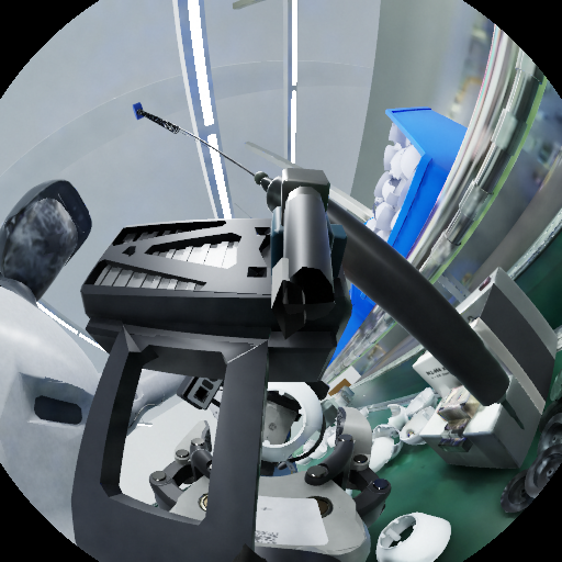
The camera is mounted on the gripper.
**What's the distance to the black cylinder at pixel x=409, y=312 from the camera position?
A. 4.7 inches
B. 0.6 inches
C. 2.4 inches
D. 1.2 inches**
A.

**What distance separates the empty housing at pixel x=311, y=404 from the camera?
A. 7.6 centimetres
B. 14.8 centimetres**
B.

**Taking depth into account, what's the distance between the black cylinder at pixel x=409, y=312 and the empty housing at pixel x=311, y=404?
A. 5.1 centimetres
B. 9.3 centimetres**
B.

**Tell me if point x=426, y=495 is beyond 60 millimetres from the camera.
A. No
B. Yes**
B.

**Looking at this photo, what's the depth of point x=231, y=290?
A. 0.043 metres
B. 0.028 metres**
A.

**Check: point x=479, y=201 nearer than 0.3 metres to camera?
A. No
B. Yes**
B.

